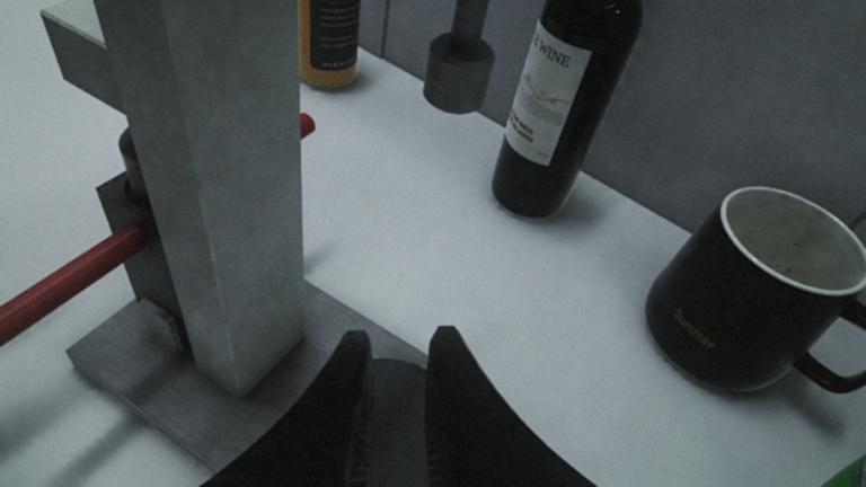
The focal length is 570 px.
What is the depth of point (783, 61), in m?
0.352
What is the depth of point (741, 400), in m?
0.351
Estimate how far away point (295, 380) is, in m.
0.300
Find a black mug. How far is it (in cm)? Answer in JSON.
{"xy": [777, 307], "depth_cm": 29.9}
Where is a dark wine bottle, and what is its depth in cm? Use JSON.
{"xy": [551, 158], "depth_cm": 38.9}
